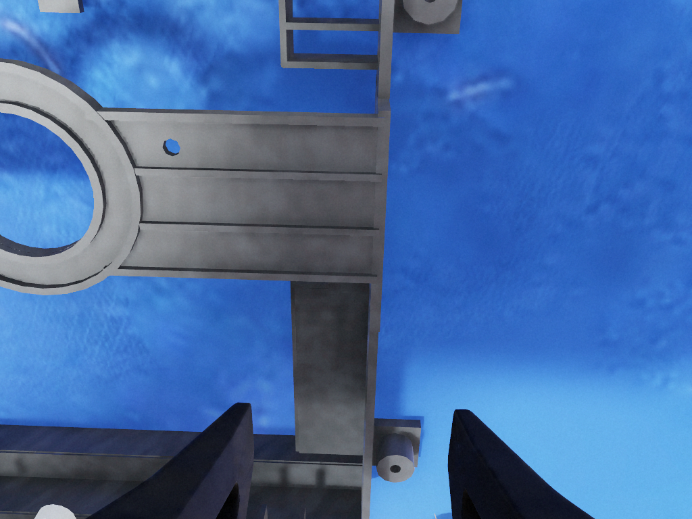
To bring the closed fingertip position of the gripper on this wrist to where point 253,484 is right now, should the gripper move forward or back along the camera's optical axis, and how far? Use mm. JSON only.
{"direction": "forward", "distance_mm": 49}

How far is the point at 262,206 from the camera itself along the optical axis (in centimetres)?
10.1

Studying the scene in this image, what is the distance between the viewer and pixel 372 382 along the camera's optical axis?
123 millimetres

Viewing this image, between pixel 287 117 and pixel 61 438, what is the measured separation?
0.125 metres

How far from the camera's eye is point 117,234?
0.105 metres

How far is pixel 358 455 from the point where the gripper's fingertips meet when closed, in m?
0.047

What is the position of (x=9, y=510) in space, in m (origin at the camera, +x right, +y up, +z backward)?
(-0.089, -0.066, -0.155)

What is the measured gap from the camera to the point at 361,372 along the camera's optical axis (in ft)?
0.474

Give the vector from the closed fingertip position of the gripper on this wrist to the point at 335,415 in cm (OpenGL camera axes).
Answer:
(-0.4, -0.7, -3.7)

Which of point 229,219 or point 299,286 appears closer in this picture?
point 229,219

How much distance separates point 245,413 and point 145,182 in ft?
0.145

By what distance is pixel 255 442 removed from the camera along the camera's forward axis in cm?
16.6

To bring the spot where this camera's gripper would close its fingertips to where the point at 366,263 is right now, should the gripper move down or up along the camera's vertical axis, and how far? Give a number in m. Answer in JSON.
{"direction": "up", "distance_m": 0.033}

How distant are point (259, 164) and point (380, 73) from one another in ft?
0.084

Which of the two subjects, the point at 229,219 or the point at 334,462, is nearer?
the point at 229,219

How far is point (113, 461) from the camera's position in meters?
0.161

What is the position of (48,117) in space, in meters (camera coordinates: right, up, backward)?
(-0.048, 0.023, -0.095)

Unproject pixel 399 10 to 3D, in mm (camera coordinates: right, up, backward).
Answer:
(10, 48, -114)

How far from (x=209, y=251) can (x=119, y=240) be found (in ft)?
0.054

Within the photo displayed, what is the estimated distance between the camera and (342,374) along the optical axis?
145mm

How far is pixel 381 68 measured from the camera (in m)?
0.099

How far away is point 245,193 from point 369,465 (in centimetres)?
7.0

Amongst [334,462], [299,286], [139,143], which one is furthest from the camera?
[334,462]

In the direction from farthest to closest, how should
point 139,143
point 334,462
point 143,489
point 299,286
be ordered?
point 334,462 → point 299,286 → point 139,143 → point 143,489

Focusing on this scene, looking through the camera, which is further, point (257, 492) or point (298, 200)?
point (257, 492)

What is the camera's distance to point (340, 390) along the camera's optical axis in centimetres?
14.7

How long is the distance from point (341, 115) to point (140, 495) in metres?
0.062
